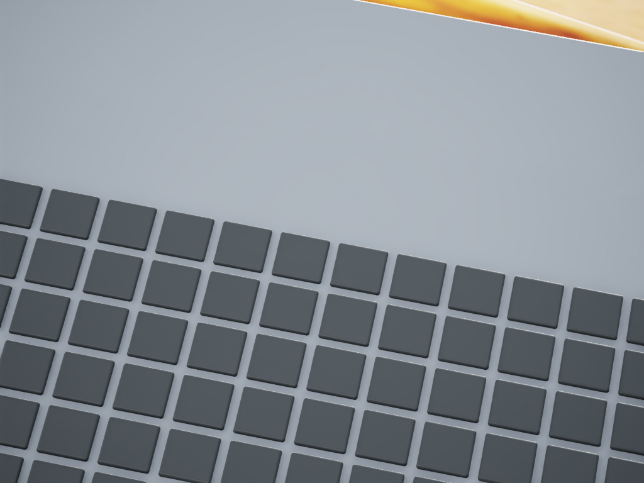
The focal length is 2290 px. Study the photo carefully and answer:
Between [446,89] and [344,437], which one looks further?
[446,89]

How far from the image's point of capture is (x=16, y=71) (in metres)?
0.751

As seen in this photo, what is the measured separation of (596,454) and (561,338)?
41 millimetres

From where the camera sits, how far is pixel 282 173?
73.4 cm

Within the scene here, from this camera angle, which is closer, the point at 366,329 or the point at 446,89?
the point at 366,329

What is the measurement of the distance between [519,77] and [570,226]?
0.193ft

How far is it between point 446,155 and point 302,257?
0.061 meters

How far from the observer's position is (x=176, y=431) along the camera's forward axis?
68.7 cm

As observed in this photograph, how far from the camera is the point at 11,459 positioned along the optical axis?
68.1 cm

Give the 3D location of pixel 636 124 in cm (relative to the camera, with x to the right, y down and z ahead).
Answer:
(10.3, -3.8, 74.7)

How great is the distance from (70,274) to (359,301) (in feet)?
0.296

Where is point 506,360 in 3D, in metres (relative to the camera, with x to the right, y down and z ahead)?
(0.057, 0.037, 0.702)

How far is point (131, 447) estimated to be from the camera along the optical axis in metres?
0.684

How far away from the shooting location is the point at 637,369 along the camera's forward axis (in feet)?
2.301

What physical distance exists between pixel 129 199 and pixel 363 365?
9.4 centimetres

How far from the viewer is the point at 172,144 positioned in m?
0.739

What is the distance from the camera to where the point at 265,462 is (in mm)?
682

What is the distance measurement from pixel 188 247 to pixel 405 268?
6.8 centimetres

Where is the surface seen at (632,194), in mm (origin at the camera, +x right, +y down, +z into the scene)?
(100, -15, 734)

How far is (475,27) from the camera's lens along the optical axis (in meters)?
0.765
